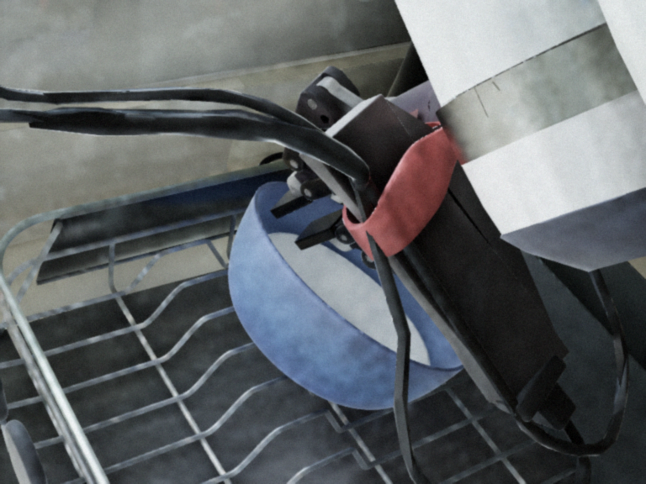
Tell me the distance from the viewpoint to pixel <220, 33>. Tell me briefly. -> The range from the camera to pixel <220, 33> is 73.9 centimetres.
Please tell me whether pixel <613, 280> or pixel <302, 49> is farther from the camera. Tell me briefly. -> Checking pixel <613, 280> against pixel <302, 49>, the farther from the camera turns out to be pixel <302, 49>.
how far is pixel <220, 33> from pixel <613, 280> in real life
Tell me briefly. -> Straight-line distance, pixel <613, 280> to pixel <220, 33>: 34.8 centimetres.
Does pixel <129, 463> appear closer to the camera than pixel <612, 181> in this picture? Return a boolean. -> False
